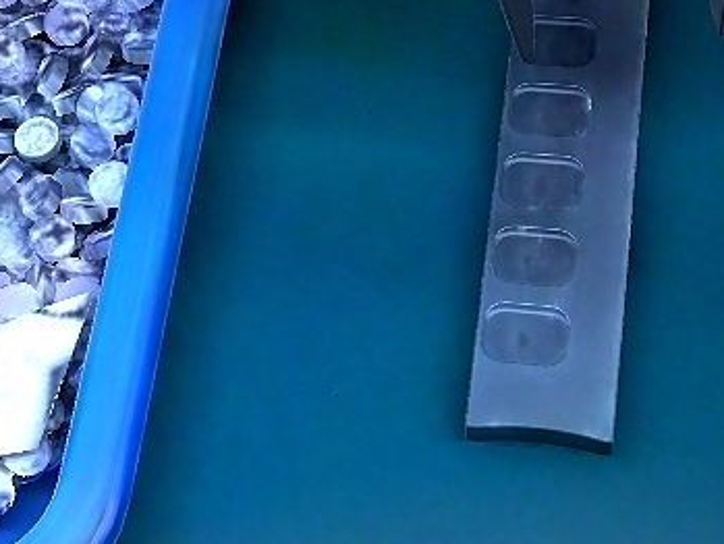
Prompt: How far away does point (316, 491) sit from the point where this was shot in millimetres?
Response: 384 millimetres

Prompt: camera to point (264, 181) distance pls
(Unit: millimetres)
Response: 419 millimetres

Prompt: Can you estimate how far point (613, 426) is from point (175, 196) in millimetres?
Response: 114 millimetres

